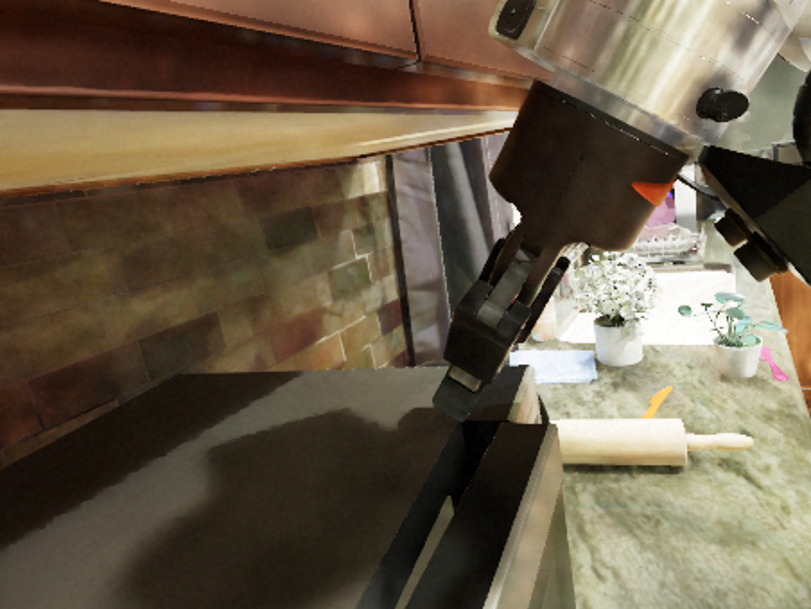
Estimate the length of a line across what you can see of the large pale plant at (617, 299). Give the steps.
Physical size ≈ 24.0 cm
Endpoints: (605, 364), (627, 253)
Size in the image = √((627 - 605)² + (364 - 253)²) = 113 px
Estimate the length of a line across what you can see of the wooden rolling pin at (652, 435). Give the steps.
Physical size ≈ 6.3 cm
Endpoints: (652, 418), (652, 464)
Size in the image = 464 - 418 = 46 px
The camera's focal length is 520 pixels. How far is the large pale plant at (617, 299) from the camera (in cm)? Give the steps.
Distance from the camera = focal length × physical size / size in the image = 520 × 24.0 / 113 = 110.4 cm
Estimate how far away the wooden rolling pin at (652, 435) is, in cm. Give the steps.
Distance from the camera = focal length × physical size / size in the image = 520 × 6.3 / 46 = 71.2 cm
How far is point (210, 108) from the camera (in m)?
0.197
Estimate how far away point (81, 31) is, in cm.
14.8
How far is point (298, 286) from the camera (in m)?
0.737
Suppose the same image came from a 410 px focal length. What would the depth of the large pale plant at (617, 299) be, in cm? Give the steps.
Distance from the camera = focal length × physical size / size in the image = 410 × 24.0 / 113 = 87.1 cm
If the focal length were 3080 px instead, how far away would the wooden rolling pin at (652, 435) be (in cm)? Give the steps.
Distance from the camera = focal length × physical size / size in the image = 3080 × 6.3 / 46 = 421.8 cm
